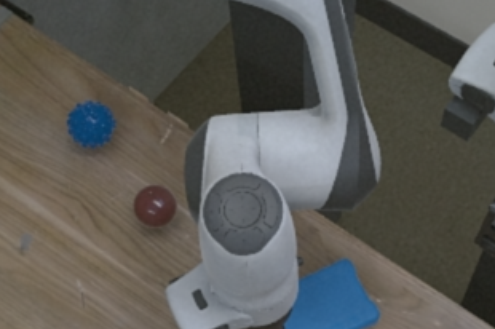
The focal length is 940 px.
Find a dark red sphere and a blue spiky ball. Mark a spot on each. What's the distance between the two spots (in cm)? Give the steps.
Dark red sphere: pixel (162, 203), depth ≈ 114.8 cm
Blue spiky ball: pixel (101, 122), depth ≈ 119.9 cm
Gap in the image plane ≈ 13.6 cm
Depth gap = 119.9 - 114.8 = 5.1 cm
Distance = √(gap in the image plane² + depth gap²) = √(13.6² + 5.1²) = 14.5 cm
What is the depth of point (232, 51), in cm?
236.2
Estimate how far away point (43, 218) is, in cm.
119.8
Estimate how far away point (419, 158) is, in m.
2.221
